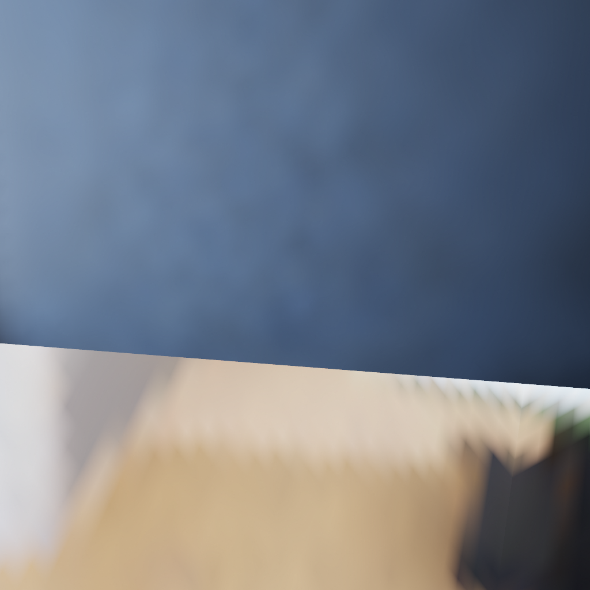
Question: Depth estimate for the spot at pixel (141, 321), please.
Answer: approximately 1.8m

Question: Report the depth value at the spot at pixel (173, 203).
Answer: approximately 1.7m

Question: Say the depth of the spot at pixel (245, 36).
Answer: approximately 1.6m

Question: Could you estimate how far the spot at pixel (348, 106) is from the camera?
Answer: approximately 1.6m

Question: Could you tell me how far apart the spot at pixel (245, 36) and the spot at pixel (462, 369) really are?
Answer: approximately 1.2m

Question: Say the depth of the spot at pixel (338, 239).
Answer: approximately 1.7m

